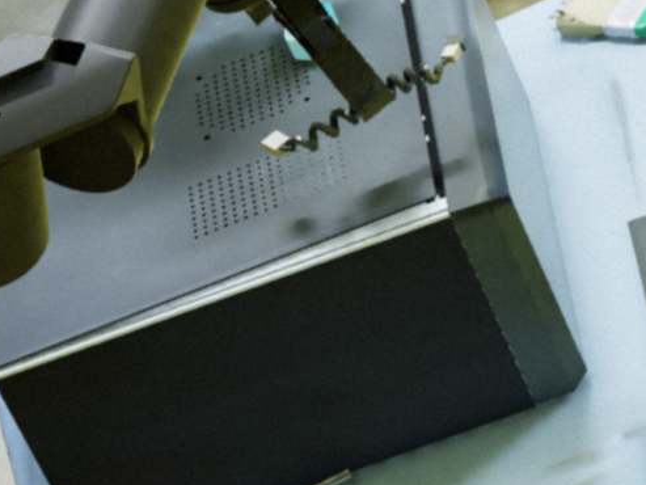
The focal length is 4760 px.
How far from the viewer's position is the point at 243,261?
10.034 feet

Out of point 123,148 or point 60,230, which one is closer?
point 123,148

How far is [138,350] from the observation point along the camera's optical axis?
3.06 m

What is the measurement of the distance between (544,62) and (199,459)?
0.47 metres

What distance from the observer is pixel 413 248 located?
303.4 cm

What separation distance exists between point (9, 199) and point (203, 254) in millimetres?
440

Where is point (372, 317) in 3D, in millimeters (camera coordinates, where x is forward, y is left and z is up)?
(3063, -32, -49)

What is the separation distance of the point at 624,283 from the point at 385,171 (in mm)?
207

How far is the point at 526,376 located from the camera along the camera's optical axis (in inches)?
122.11

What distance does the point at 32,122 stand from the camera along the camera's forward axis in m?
2.63

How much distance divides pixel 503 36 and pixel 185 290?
49.6 centimetres

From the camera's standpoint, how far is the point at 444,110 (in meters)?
3.11

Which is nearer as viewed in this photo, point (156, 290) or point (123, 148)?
point (123, 148)

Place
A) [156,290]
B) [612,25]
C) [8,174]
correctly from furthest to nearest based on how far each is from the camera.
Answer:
[612,25] > [156,290] > [8,174]

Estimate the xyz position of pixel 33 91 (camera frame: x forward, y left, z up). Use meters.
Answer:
(2.655, 0.161, 0.084)

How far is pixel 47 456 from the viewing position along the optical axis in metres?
3.11

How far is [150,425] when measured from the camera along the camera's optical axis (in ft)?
10.17
